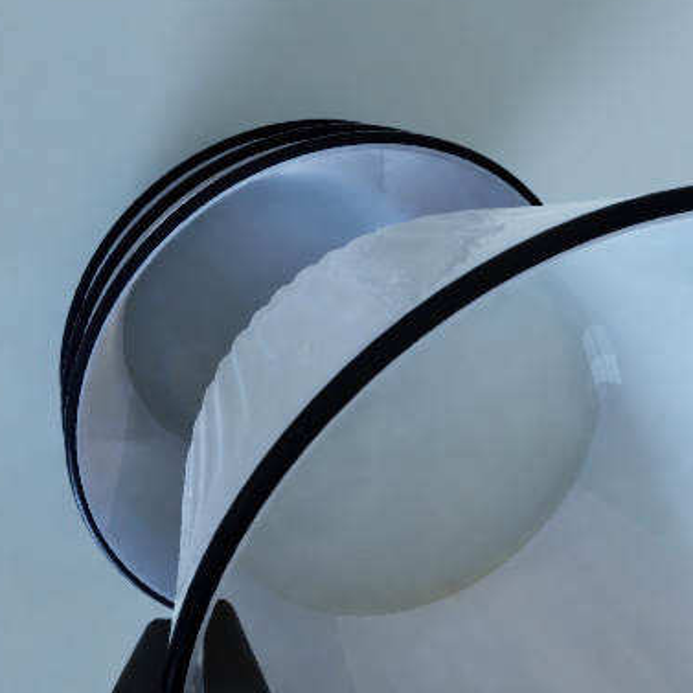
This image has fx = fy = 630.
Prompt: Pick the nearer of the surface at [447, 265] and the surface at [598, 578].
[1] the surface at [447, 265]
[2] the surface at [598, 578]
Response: 1

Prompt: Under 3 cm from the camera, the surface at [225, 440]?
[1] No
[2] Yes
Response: 1

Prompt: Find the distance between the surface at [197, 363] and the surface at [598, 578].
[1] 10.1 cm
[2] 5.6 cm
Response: 1

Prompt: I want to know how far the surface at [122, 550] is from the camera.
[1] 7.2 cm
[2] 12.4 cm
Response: 2

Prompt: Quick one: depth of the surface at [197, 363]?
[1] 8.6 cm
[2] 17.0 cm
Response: 2

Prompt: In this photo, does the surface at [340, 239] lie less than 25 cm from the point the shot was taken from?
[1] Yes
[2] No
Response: 1

